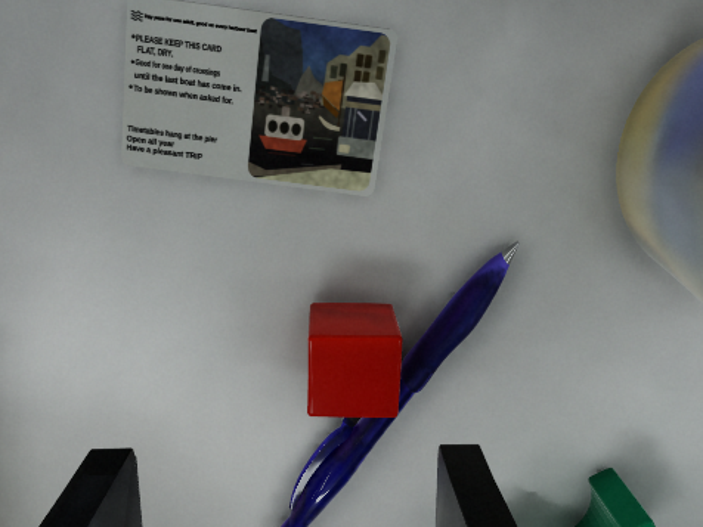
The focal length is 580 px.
<question>Determine the axial distance between the fingertips and the red cube located at (352,383). [mm]</question>
<answer>75 millimetres.</answer>
<question>how much sideways and how much vertical for the gripper to target the spot at pixel (319,505)
[mm]</question>
<answer>5 millimetres to the right / 79 millimetres down.</answer>
<question>where's the spot at pixel (70,208) from the tool tip, lateral vertical and depth
[mm]</question>
<answer>82 millimetres to the left / 32 millimetres up / 105 millimetres forward.</answer>
<question>to point at the small picture card located at (309,120) how must the gripper move in left right and up down
[mm]</question>
<answer>2 millimetres to the right / 62 millimetres up.</answer>
<question>Tell me whether the jaws would still fall short of the purple pen located at (328,462) once pushed 60 millimetres along their axis.</question>
<answer>Yes.</answer>
